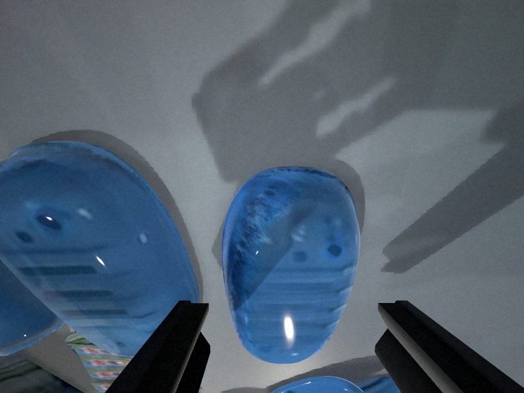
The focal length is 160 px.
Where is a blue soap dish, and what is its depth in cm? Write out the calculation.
Position in the image: (284, 277)
Opposite edges: (222, 265), (357, 265)
Size in the image = 357 − 222 = 135 px
True size ≈ 4.8 cm
Distance = focal length × true size / size in the image = 160 × 4.8 / 135 = 5.7 cm
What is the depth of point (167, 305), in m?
0.068
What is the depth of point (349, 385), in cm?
11.7
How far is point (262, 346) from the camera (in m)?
0.074
